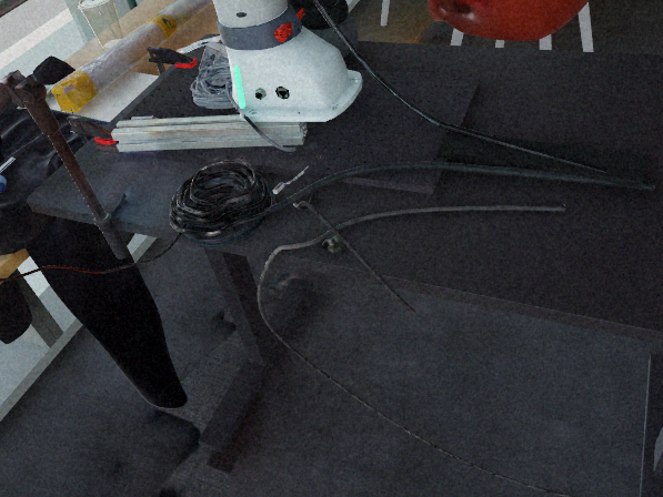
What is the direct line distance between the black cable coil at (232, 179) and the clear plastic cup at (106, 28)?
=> 0.91 m.
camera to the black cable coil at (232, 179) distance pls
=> 0.97 m.
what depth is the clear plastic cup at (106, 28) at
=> 1.61 m.
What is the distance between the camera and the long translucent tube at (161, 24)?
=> 1.57 m.
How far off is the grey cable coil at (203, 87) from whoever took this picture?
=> 1.14 m.
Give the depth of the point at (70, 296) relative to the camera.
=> 1.22 m.
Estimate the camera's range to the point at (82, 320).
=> 1.26 m.
